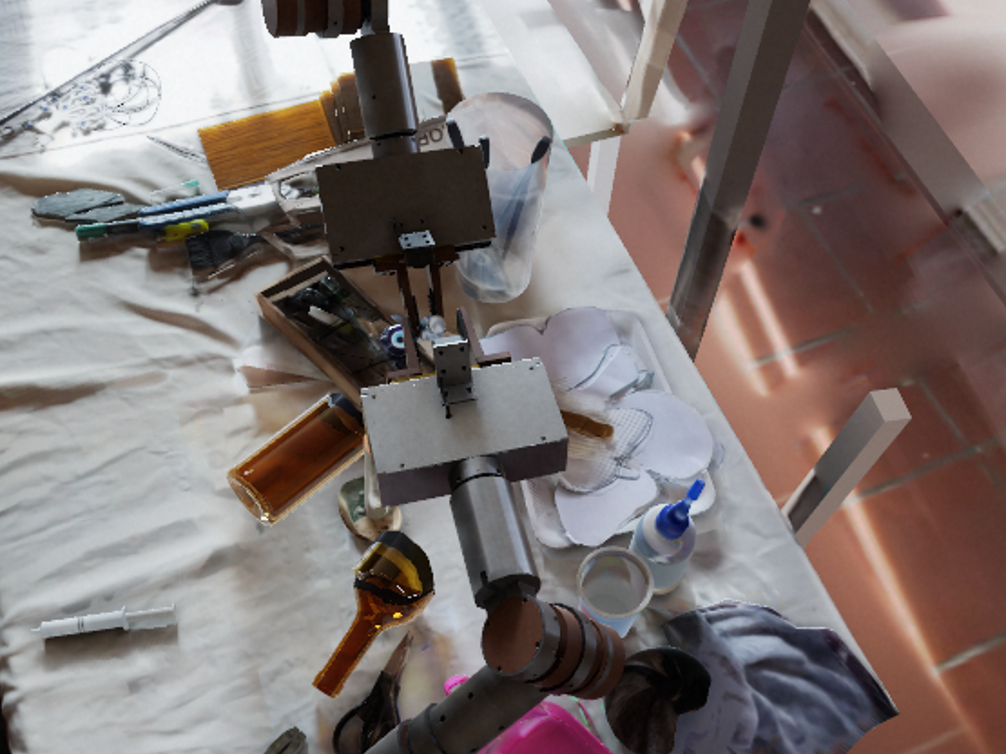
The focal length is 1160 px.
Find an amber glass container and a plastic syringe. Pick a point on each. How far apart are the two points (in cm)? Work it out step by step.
Amber glass container: at (323, 450), depth ~ 119.9 cm
Plastic syringe: at (46, 629), depth ~ 112.3 cm
Gap across the image ~ 30.2 cm
Depth gap = 119.9 - 112.3 = 7.6 cm
Total distance = sqrt(gap across the image**2 + depth gap**2) = sqrt(30.2**2 + 7.6**2) = 31.1 cm
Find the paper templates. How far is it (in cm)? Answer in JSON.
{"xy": [590, 483], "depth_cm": 126.0}
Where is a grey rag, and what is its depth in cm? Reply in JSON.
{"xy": [778, 725], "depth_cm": 113.3}
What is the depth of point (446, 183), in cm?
101.0
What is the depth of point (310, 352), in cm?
131.8
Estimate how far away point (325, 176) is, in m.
0.99
